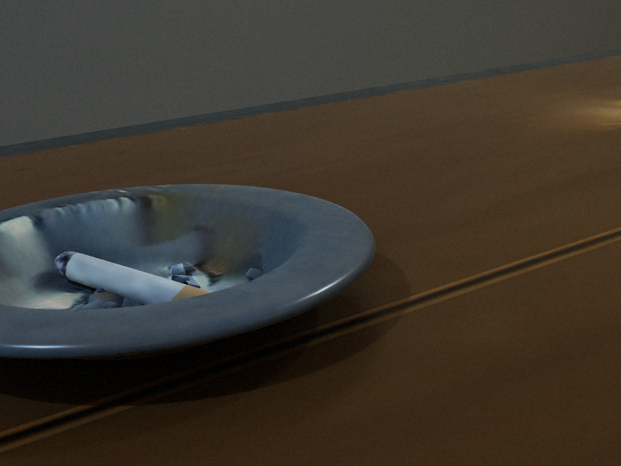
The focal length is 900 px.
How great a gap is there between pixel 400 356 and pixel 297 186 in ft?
0.53

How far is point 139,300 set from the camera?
232mm

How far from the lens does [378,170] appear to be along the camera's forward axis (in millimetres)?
377

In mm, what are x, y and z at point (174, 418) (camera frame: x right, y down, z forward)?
(-28, 38, 183)

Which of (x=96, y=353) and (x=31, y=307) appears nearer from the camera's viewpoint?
(x=96, y=353)

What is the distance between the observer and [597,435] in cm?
17.0

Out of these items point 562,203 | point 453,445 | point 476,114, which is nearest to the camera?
point 453,445

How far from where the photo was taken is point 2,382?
0.665 ft

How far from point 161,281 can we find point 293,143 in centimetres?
21.9

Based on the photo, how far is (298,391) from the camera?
19.2 centimetres

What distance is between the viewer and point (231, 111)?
53.3cm

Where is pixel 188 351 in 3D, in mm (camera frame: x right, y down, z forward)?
(-29, 28, 214)

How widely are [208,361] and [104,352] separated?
36 millimetres

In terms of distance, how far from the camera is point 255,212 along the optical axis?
0.27 meters

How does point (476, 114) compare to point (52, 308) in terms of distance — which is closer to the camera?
point (52, 308)

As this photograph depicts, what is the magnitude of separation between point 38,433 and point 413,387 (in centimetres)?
7.8

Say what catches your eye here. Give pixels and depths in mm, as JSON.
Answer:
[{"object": "white cigarette", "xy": [75, 266], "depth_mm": 248}]

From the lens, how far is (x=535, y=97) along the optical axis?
0.53m
